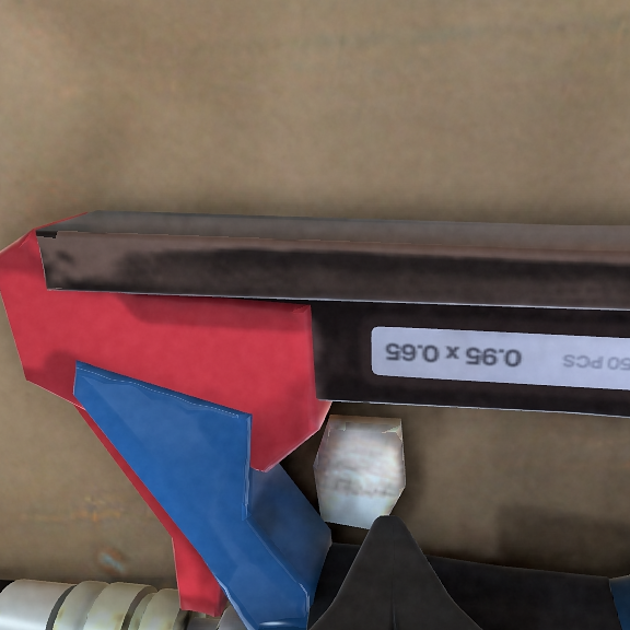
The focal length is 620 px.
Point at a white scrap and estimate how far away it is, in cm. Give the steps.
Position in the image: (356, 498)
Opposite edges: (313, 469), (405, 474)
Apparent size = sqrt((405 - 313)^2 + (474 - 469)^2) = 92 px
Actual size ≈ 1.9 cm
Distance from the camera = focal length * actual size / apparent size = 620 * 1.9 / 92 = 12.8 cm
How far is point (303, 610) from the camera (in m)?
0.117
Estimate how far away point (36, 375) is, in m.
0.108
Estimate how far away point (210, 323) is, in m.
0.100
